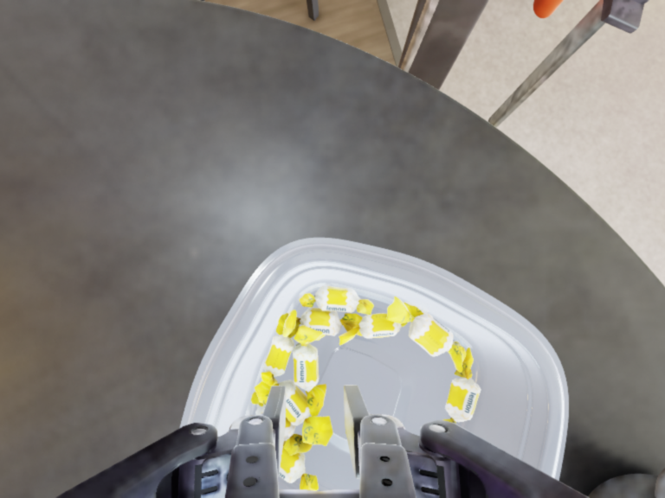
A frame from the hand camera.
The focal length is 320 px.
* **point-to-point distance the spot at pixel (180,171)–the sweet @ (307,377):** 161 mm
* **point-to-point distance the candy @ (326,292)–the spot at pixel (525,471):** 127 mm
* **point-to-point distance the spot at pixel (142,185)–the spot at pixel (657,399):** 355 mm
* **point-to-point distance the spot at pixel (552,330)–the spot at pixel (338,125):** 189 mm
* **distance camera to the candy @ (326,292):** 198 mm
* **shallower of the spot at pixel (142,185) and the spot at pixel (525,471):** The spot at pixel (525,471)
